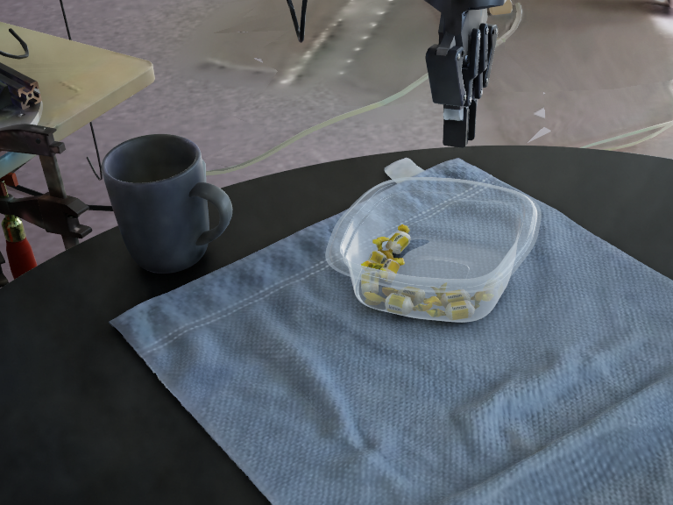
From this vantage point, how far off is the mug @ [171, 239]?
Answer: 4.1 ft
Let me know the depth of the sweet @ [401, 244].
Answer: 4.1 ft
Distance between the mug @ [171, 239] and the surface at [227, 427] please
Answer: 0.7 ft
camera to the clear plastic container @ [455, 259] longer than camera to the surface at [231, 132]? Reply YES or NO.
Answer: NO
